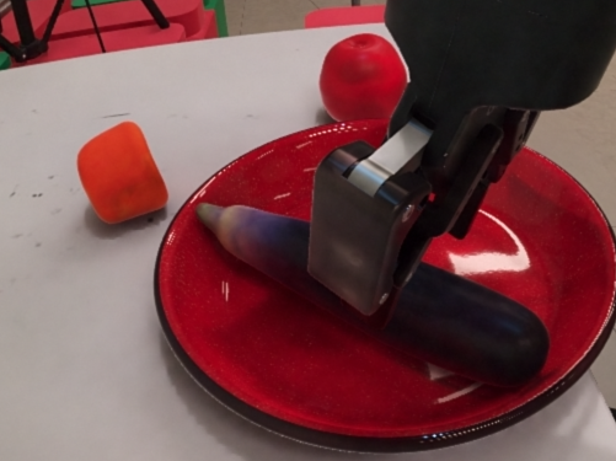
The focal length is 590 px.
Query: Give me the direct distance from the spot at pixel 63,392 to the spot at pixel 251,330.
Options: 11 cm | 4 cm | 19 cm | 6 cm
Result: 11 cm
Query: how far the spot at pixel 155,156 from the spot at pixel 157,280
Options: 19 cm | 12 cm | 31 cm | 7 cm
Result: 19 cm
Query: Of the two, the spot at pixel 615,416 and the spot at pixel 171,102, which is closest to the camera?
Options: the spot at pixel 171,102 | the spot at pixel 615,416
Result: the spot at pixel 171,102
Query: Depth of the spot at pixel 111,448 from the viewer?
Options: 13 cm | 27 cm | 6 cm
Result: 27 cm
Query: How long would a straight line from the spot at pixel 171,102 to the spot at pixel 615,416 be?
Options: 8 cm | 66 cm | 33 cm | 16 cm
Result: 66 cm
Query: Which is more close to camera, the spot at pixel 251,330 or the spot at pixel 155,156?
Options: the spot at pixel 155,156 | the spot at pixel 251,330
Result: the spot at pixel 251,330
